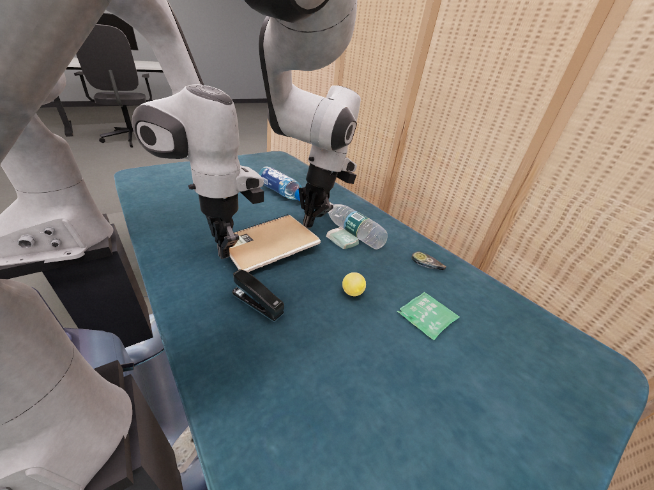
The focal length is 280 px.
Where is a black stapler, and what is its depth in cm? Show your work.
Location: (244, 289)
Edge pixels: (233, 278), (283, 312)
Span in pixels = sqrt((283 - 233)^2 + (312 - 278)^2) = 60 px
Real span ≈ 12.0 cm
Distance = focal length * real span / span in pixels = 280 * 12.0 / 60 = 56.0 cm
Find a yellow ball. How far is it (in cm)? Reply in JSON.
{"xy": [357, 287], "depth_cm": 59.6}
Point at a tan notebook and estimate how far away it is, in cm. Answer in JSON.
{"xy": [290, 231], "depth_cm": 76.0}
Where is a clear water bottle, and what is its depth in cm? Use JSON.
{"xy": [378, 233], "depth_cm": 74.0}
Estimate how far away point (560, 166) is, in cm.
75.0
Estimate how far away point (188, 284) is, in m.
0.610
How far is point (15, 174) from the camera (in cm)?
53.5
